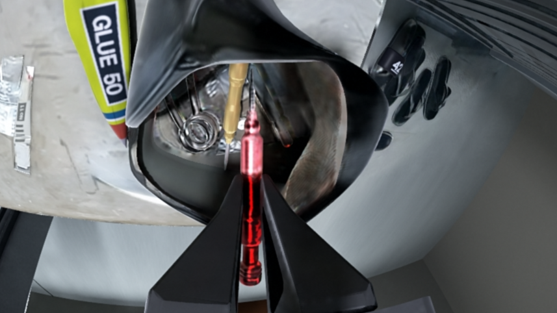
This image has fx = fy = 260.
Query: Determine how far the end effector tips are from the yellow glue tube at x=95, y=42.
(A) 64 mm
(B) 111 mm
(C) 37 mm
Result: B
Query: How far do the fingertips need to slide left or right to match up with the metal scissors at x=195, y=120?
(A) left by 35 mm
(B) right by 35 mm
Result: A
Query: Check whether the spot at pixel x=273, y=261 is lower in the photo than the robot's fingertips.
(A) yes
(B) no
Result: A
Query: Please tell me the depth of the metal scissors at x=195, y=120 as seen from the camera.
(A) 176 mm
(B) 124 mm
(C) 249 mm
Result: A
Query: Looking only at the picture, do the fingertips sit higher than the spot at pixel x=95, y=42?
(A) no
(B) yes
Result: A
